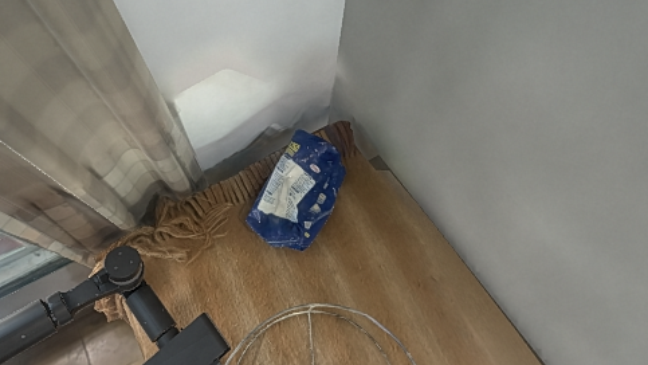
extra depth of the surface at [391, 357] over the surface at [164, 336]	12.2 cm.
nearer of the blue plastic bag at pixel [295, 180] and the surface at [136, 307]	The surface at [136, 307].
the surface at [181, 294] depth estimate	78.6 cm.
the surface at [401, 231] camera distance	87.6 cm.
